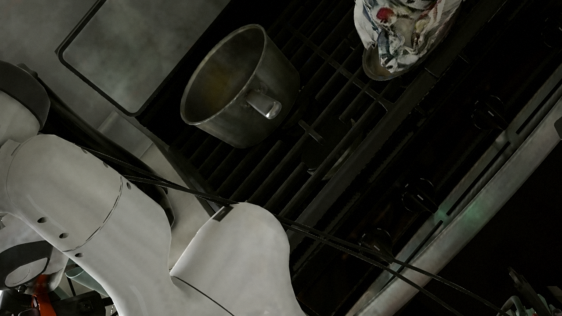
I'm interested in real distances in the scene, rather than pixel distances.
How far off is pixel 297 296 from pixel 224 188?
10.89 inches

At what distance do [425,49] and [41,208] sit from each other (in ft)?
2.480

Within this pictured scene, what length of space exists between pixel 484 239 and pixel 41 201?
88.2cm

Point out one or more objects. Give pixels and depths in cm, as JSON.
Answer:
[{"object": "grate", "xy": [346, 170], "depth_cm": 234.0}, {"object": "stove knob", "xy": [420, 188], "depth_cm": 235.8}, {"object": "larger pot", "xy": [243, 103], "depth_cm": 251.1}]

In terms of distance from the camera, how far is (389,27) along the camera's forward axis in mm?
2350

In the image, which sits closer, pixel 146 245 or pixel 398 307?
pixel 146 245

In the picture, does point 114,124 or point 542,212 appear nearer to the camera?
point 542,212

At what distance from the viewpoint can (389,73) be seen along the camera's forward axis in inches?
94.51

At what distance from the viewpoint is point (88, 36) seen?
273.3 cm

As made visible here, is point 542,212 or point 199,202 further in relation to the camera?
point 199,202

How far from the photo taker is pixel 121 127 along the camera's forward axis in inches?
115.73

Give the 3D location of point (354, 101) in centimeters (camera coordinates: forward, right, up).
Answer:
(243.6, 10.9, 8.4)

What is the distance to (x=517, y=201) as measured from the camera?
244.5cm

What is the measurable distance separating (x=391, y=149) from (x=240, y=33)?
1.330ft

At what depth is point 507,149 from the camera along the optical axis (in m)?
2.407

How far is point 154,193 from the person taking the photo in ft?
8.951

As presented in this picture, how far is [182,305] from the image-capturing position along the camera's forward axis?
1.869 metres

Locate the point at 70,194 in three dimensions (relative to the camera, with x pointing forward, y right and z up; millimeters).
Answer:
(1778, -229, -39)
